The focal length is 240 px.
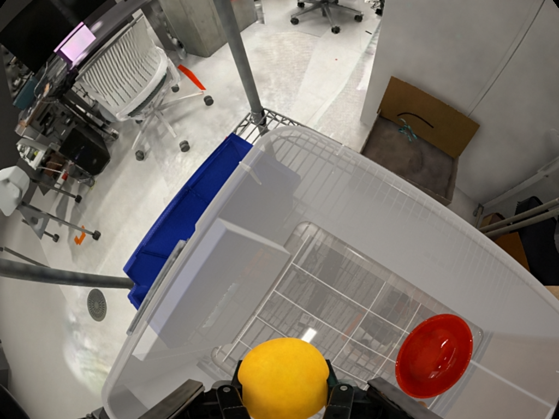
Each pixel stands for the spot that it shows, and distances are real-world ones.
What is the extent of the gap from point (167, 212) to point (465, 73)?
1.03m

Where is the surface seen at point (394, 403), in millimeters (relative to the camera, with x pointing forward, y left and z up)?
(78, -56, -94)

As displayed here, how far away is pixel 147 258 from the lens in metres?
0.35

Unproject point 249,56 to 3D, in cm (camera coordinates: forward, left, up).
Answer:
(159.5, 23.9, 120.8)

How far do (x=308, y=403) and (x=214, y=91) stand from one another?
1.78 metres

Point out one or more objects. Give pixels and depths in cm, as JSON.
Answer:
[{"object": "yellow-orange oval ball", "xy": [292, 382], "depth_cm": 10.8}, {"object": "red bowl", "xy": [426, 352], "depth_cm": 32.8}]

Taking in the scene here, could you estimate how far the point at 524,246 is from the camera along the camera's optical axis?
539 millimetres

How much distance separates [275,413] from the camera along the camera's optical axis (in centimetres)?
10.0

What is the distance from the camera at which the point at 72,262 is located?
4.264 ft

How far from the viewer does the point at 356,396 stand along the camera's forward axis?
100 mm

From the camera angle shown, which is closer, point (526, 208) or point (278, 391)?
point (278, 391)

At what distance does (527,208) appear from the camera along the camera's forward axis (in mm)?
573

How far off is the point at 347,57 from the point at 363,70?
0.18 m

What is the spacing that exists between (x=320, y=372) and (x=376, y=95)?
1228 mm

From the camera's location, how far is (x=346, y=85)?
1.39 m

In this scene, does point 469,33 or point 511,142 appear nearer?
point 469,33

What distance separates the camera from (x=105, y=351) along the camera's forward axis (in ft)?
3.55

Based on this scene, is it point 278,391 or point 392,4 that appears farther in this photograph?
point 392,4
